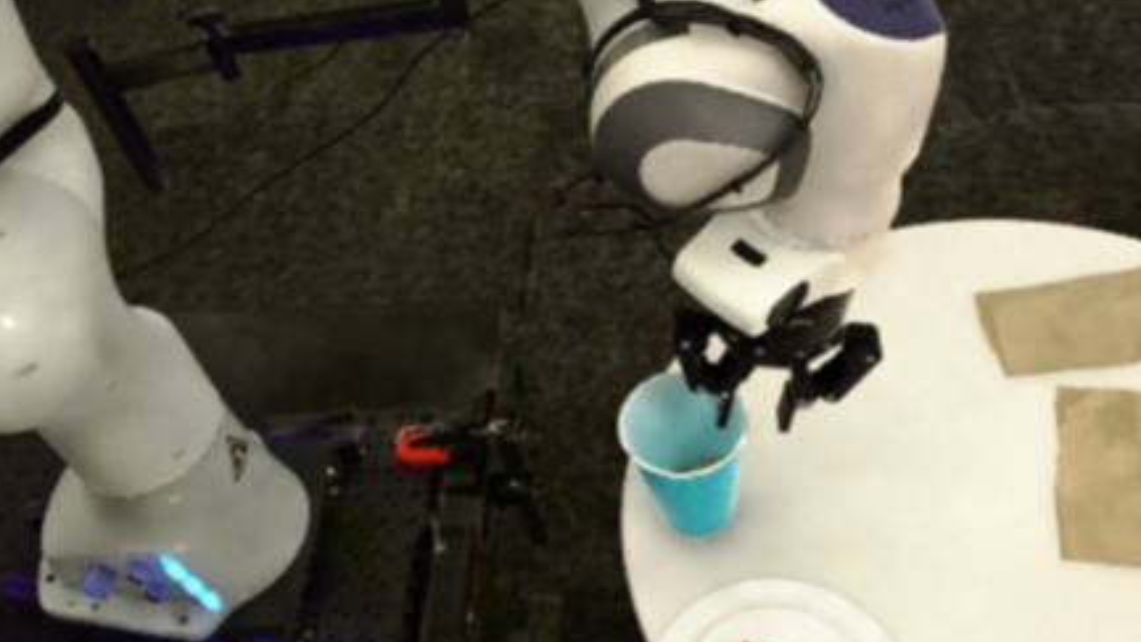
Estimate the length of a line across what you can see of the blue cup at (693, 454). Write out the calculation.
True size ≈ 8.8 cm
Endpoints: (621, 441), (739, 463)
Size in the image = √((739 - 621)² + (463 - 441)²) = 120 px
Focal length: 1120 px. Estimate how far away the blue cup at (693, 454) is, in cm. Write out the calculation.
Depth = focal length × true size / size in the image = 1120 × 8.8 / 120 = 82.1 cm
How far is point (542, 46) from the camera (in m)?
2.617
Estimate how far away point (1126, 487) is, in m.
0.848
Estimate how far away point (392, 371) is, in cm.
108.4
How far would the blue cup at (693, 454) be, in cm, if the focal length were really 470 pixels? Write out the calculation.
Depth = focal length × true size / size in the image = 470 × 8.8 / 120 = 34.5 cm
